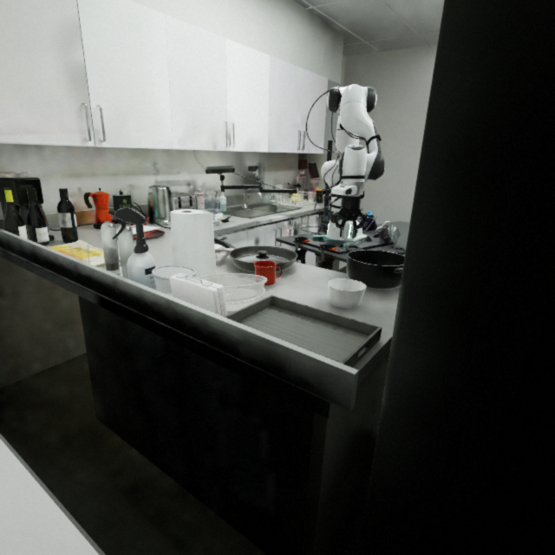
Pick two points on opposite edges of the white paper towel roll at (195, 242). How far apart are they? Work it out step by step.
Real size ~ 15.0 cm
Endpoints: (171, 244), (214, 241)
Size in the image = sqrt((214 - 171)**2 + (244 - 241)**2) = 43 px
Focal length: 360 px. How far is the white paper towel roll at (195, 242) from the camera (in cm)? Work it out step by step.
Depth = focal length * real size / size in the image = 360 * 15.0 / 43 = 125.6 cm
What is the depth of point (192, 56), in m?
2.45
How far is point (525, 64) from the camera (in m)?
0.46
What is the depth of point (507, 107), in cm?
48.4
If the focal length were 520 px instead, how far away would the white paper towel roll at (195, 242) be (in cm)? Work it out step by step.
Depth = focal length * real size / size in the image = 520 * 15.0 / 43 = 181.4 cm
